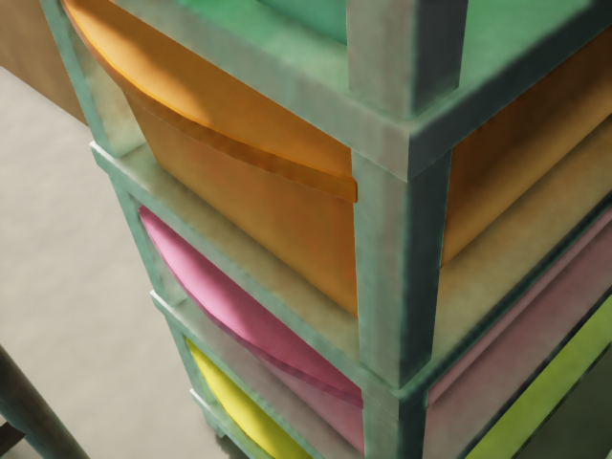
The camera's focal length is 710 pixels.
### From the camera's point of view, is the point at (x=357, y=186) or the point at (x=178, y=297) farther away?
The point at (x=178, y=297).

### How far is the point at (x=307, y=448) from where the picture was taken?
~49.8 cm.

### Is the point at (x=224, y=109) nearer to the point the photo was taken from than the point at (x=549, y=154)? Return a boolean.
True

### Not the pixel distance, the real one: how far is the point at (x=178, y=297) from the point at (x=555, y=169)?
~30.4 cm.

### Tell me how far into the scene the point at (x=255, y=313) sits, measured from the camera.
~41.2 cm.

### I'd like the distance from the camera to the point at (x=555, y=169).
~42.1 cm.

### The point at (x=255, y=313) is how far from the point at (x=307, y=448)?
~13.9 cm.

